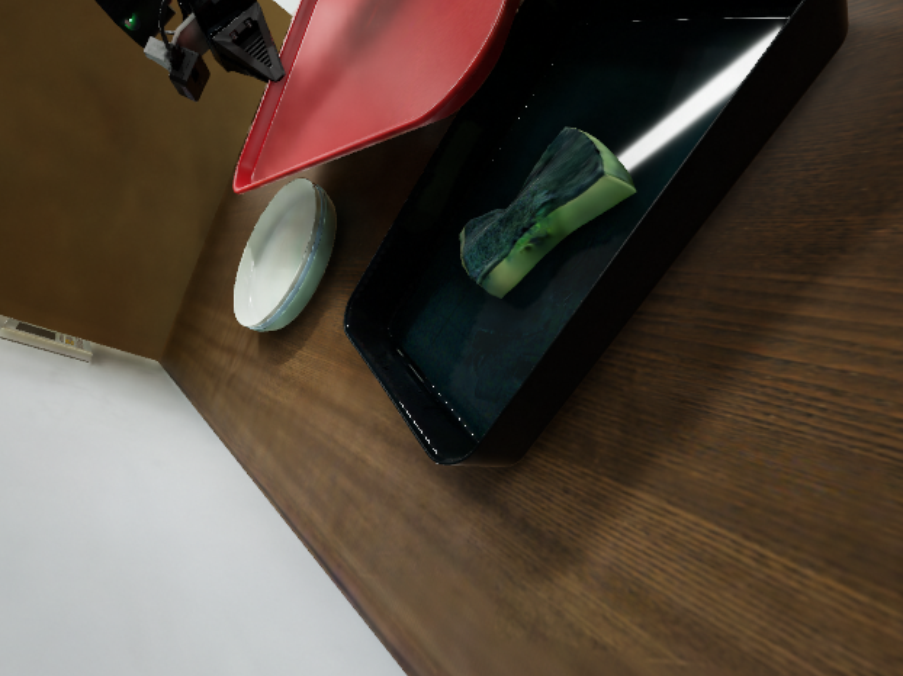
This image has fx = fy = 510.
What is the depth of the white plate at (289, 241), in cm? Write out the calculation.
Actual size ≈ 18.7 cm
Edge pixels: (244, 326), (309, 180)
Size in the image = √((309 - 244)² + (326 - 180)²) = 160 px
Distance = focal length · actual size / size in the image = 510 · 18.7 / 160 = 59.6 cm
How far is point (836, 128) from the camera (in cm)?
20.2
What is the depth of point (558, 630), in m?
0.228
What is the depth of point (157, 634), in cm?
24.2
